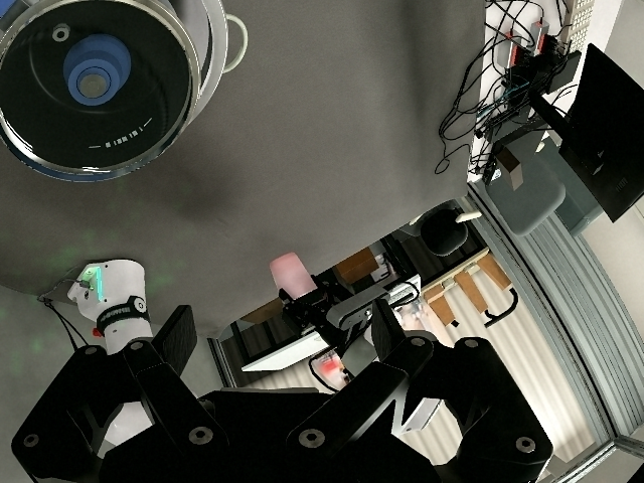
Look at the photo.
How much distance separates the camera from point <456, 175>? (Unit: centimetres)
109 cm
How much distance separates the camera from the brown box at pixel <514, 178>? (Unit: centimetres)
103 cm
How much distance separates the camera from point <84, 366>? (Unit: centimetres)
9 cm
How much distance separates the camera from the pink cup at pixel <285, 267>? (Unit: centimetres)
64 cm
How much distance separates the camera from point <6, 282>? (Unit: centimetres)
52 cm
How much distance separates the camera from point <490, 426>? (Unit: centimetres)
7 cm
